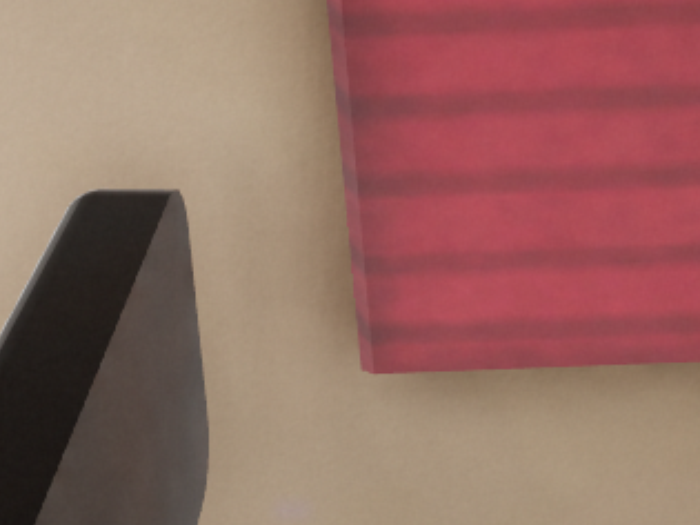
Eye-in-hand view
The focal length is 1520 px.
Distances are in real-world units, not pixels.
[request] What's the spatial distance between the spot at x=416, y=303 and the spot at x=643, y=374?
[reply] 2.3 cm
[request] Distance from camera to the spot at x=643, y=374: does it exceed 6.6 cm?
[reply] yes
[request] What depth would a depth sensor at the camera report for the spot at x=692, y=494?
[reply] 13.7 cm
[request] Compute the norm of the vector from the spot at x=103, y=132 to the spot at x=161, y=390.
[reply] 3.6 cm
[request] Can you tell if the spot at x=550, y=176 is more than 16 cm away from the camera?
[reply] no
